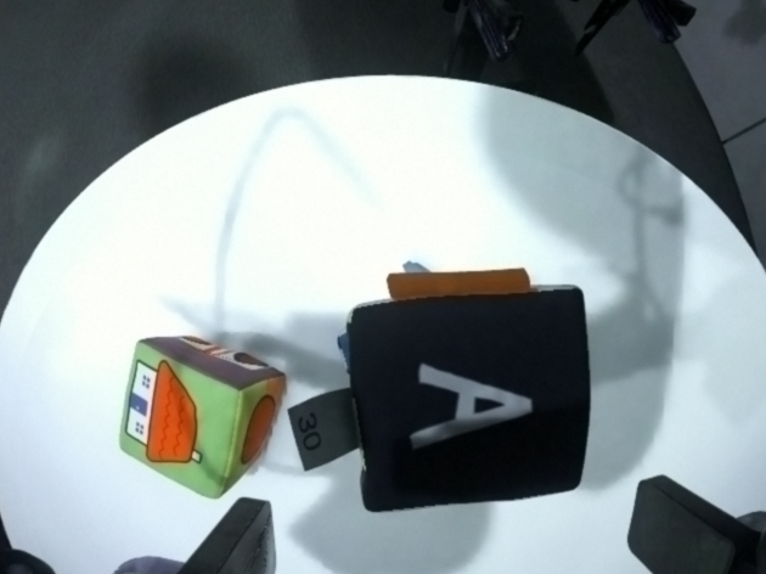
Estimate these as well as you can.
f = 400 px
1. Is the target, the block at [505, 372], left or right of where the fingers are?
Right.
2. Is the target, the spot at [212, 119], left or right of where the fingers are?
Left.
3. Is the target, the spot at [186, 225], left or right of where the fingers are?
Left.
